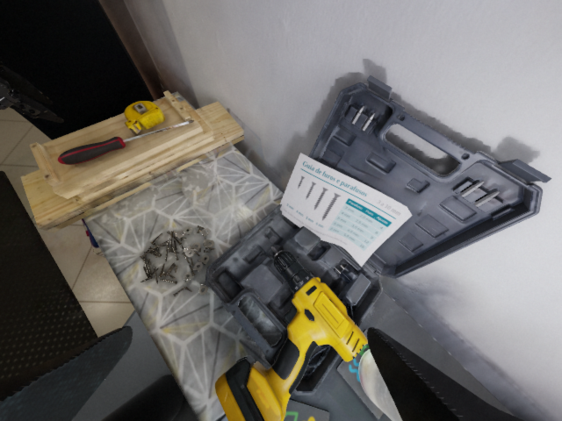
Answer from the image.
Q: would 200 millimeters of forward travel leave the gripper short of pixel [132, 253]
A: Yes
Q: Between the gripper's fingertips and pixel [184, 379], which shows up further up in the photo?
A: The gripper's fingertips are further up in the photo.
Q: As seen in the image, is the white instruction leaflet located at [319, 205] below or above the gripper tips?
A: The white instruction leaflet located at [319, 205] appears above the gripper tips in the image.
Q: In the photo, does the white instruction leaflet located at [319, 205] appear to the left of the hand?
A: No
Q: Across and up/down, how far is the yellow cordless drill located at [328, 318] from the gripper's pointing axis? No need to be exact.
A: The in-plane displacement from the gripper axis to the yellow cordless drill located at [328, 318] amounts to 8 centimeters right and 13 centimeters down.
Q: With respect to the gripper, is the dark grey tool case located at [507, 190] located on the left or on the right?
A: Right for the dark grey tool case located at [507, 190].
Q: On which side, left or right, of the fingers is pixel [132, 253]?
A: Should be left.
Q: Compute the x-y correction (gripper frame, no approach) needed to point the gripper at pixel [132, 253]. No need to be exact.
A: To center pixel [132, 253] on the tool axis, the gripper moves 29 centimeters left and 7 centimeters down.
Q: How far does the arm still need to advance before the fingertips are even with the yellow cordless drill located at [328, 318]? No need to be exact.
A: About 20 centimeters along the axis.
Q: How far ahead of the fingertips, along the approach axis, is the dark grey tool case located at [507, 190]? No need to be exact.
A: It's 15 centimeters.
